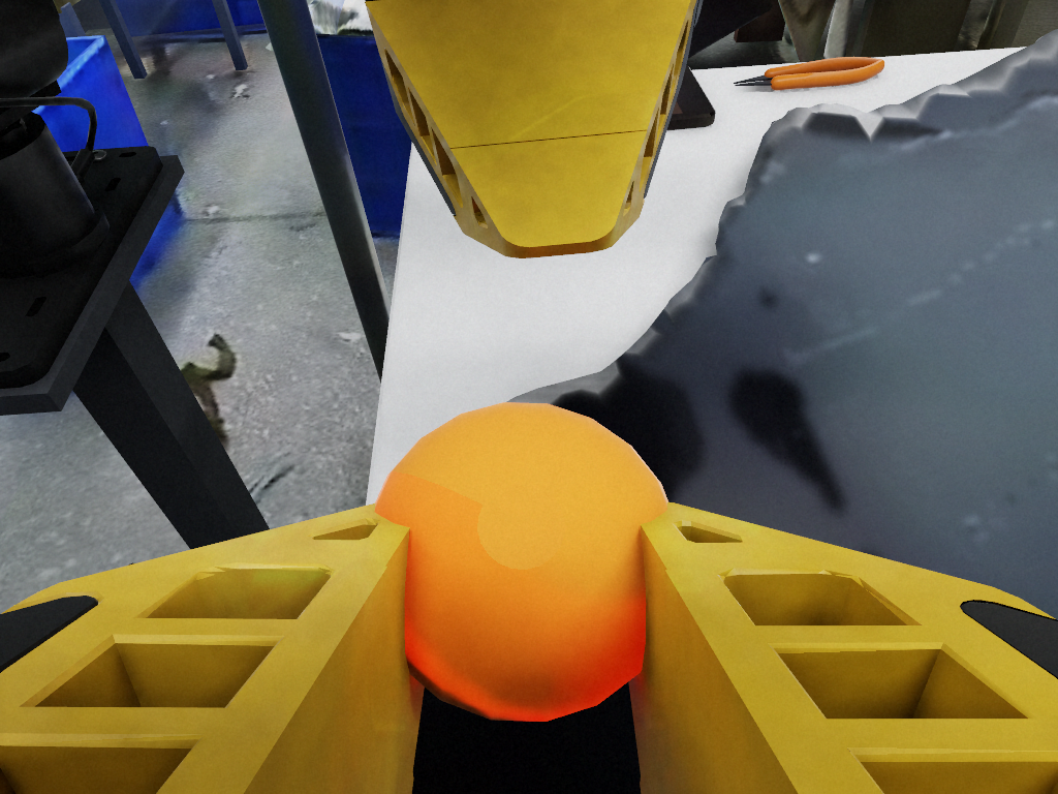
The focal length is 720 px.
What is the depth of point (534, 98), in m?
0.112
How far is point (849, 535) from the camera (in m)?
0.232
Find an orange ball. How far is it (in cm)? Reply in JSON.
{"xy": [516, 558], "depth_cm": 6.6}
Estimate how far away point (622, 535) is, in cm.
6.9
